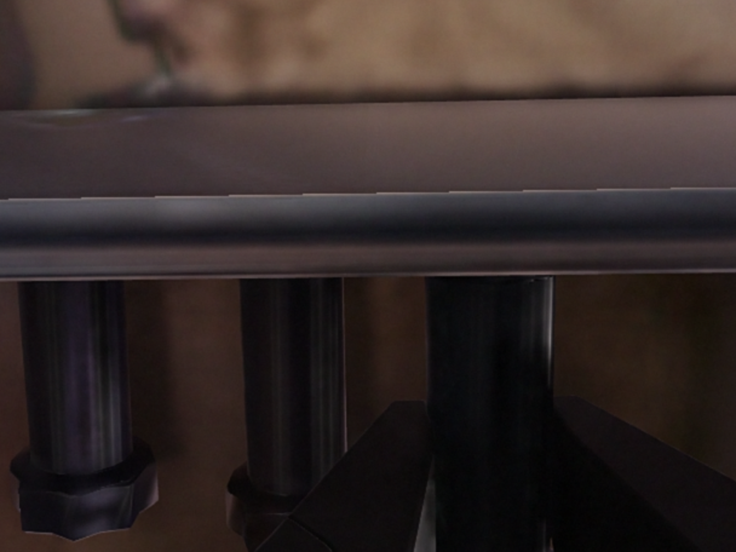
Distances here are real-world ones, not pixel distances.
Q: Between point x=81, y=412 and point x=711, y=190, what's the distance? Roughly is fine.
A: 3 in
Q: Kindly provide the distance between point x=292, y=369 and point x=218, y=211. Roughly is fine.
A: 2 in
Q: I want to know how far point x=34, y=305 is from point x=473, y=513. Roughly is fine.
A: 2 in
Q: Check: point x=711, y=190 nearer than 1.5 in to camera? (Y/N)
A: N
